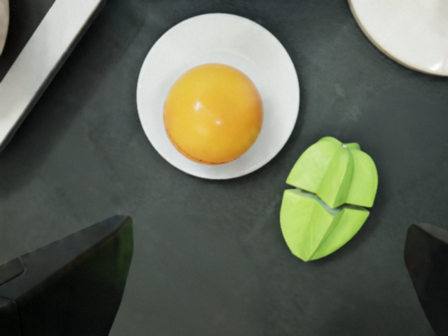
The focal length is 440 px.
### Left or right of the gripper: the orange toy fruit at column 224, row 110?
left

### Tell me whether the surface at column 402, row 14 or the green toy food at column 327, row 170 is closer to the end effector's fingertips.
the green toy food at column 327, row 170

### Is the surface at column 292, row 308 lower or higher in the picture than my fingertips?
lower

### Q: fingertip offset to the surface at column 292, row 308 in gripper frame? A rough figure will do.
right 1 inch, down 5 inches, forward 6 inches

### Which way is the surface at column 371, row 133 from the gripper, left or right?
right

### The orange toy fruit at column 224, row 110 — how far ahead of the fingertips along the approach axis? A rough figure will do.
5 inches

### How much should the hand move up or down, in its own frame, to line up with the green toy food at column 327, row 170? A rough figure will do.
down 1 inch

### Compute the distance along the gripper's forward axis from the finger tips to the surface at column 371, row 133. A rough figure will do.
7 inches

